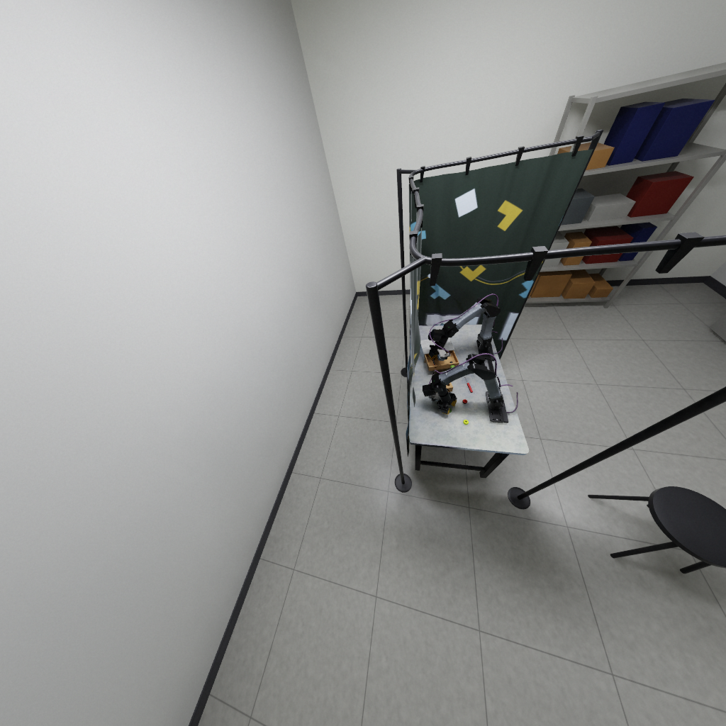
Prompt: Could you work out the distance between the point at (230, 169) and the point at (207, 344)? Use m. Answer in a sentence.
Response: The distance of the point at (230, 169) from the point at (207, 344) is about 1.04 metres.

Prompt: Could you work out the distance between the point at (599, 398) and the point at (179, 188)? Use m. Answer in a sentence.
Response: The distance of the point at (599, 398) from the point at (179, 188) is about 3.30 metres.

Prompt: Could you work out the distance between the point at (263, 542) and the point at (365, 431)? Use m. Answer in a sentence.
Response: The distance of the point at (263, 542) from the point at (365, 431) is about 1.15 metres.

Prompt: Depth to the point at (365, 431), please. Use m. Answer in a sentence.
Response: From the lens, the point at (365, 431) is about 2.13 metres away.

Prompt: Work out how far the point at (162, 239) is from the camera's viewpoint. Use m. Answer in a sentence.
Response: The scene depth at the point at (162, 239) is 0.95 metres.

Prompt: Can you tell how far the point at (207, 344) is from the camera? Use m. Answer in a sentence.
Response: The estimated depth of the point at (207, 344) from the camera is 1.17 metres.

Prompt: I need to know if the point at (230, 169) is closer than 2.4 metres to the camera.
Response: Yes.

